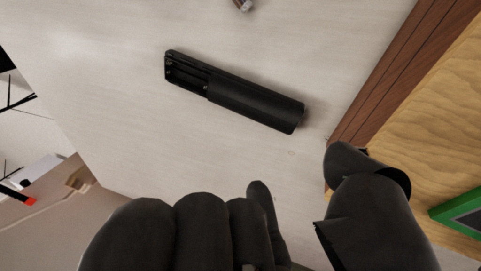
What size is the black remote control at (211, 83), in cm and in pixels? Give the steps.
Actual size ≈ 15.0 cm
Edges: (164, 64), (300, 120)
Apparent size = √((300 - 164)² + (120 - 64)²) = 147 px
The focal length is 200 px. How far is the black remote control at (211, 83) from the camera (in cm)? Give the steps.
Depth = focal length × actual size / apparent size = 200 × 15.0 / 147 = 20.4 cm
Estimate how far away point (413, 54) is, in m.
0.105
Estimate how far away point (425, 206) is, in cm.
12.5
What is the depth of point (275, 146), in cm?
23.4
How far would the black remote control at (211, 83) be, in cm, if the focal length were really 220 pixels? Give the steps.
Depth = focal length × actual size / apparent size = 220 × 15.0 / 147 = 22.4 cm
